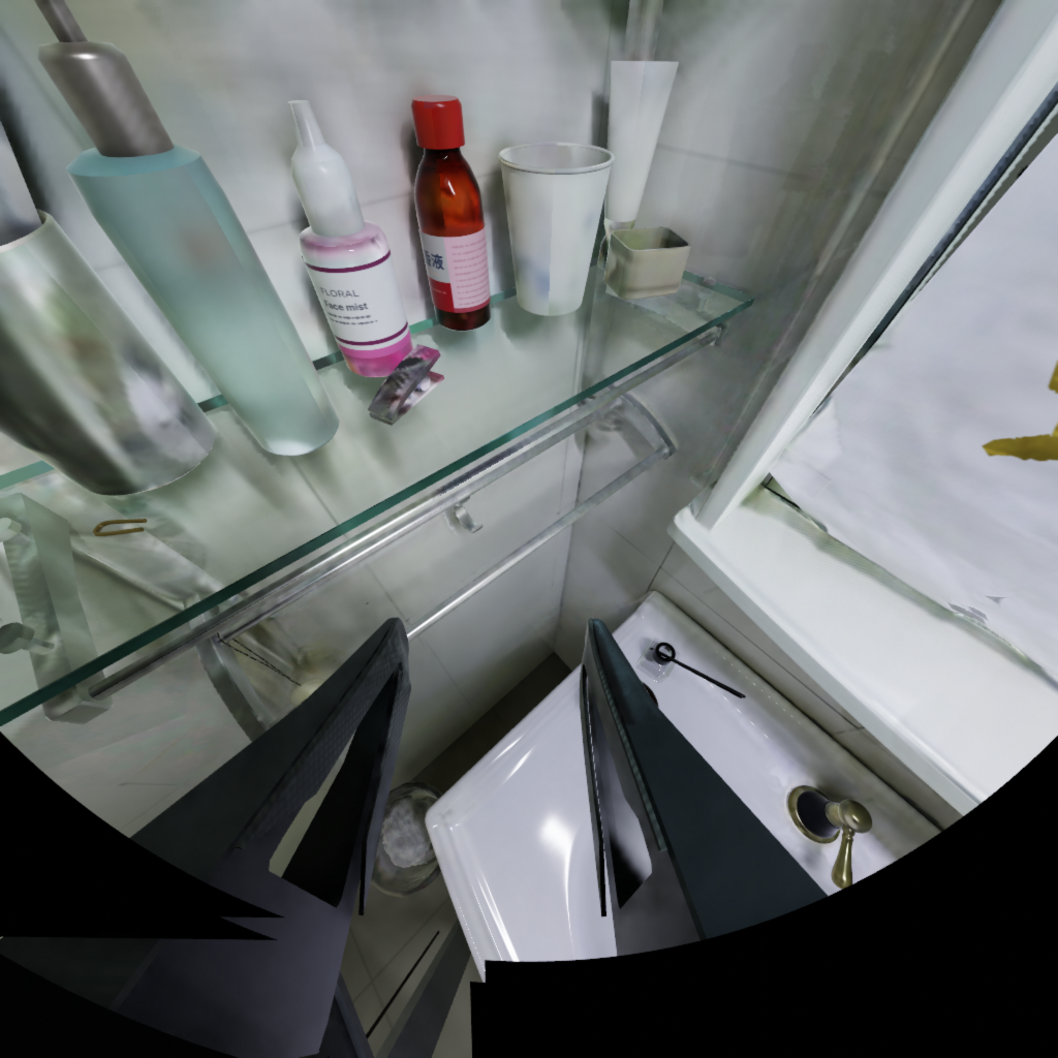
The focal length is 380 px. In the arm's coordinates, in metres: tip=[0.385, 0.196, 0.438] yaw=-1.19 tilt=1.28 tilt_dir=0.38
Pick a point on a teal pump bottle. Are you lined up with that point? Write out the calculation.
Teal pump bottle: pixel (200, 227)
Where the gripper would land if it went straight down: (523, 761)
Gap right in the image ≈ -0.093 m
Gap up in the image ≈ 0.109 m
Image right, in the arm's axes = (cos(yaw), sin(yaw)) = (cos(-1.19), sin(-1.19)) = (0.372, -0.928)
Image up, in the arm's axes = (-sin(yaw), cos(yaw)) = (0.928, 0.372)
Move = gap right * image right + gap up * image up = -0.093 * (0.372, -0.928) + 0.109 * (0.928, 0.372) = (0.067, 0.127) m
New position = tip + move = (0.385, 0.196) + (0.067, 0.127) = (0.452, 0.323) m
Distance to move = sqrt(0.067^2 + 0.127^2) = 0.144 m
Lined up (within 0.02 m)? 0.144 >= 0.02, so no
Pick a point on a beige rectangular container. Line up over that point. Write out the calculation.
Beige rectangular container: pixel (644, 263)
Where the gripper would land if it went straight down: (523, 761)
Gap right in the image ≈ 0.093 m
Gap up in the image ≈ 0.272 m
Image right, in the arm's axes = (cos(yaw), sin(yaw)) = (cos(-1.19), sin(-1.19)) = (0.372, -0.928)
Image up, in the arm's axes = (-sin(yaw), cos(yaw)) = (0.928, 0.372)
Move = gap right * image right + gap up * image up = 0.093 * (0.372, -0.928) + 0.272 * (0.928, 0.372) = (0.287, 0.015) m
New position = tip + move = (0.385, 0.196) + (0.287, 0.015) = (0.672, 0.211) m
Distance to move = sqrt(0.287^2 + 0.015^2) = 0.287 m
Lined up to begin with (within 0.02 m)? 0.287 >= 0.02, so no
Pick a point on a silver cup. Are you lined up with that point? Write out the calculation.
Silver cup: pixel (85, 381)
Where the gripper would land if it went straight down: (523, 761)
Gap right in the image ≈ -0.152 m
Gap up in the image ≈ 0.086 m
Image right, in the arm's axes = (cos(yaw), sin(yaw)) = (cos(-1.19), sin(-1.19)) = (0.372, -0.928)
Image up, in the arm's axes = (-sin(yaw), cos(yaw)) = (0.928, 0.372)
Move = gap right * image right + gap up * image up = -0.152 * (0.372, -0.928) + 0.086 * (0.928, 0.372) = (0.023, 0.173) m
New position = tip + move = (0.385, 0.196) + (0.023, 0.173) = (0.408, 0.369) m
Distance to move = sqrt(0.023^2 + 0.173^2) = 0.175 m
Lined up (within 0.02 m)? 0.175 >= 0.02, so no
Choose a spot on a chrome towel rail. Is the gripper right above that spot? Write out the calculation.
Chrome towel rail: pixel (234, 693)
Where the gripper would land if it went straight down: (523, 761)
Gap right in the image ≈ -0.192 m
Gap up in the image ≈ 0.018 m
Image right, in the arm's axes = (cos(yaw), sin(yaw)) = (cos(-1.19), sin(-1.19)) = (0.372, -0.928)
Image up, in the arm's axes = (-sin(yaw), cos(yaw)) = (0.928, 0.372)
Move = gap right * image right + gap up * image up = -0.192 * (0.372, -0.928) + 0.018 * (0.928, 0.372) = (-0.055, 0.185) m
New position = tip + move = (0.385, 0.196) + (-0.055, 0.185) = (0.330, 0.381) m
Distance to move = sqrt((-0.055)^2 + 0.185^2) = 0.193 m
Lined up (within 0.02 m)? 0.193 >= 0.02, so no
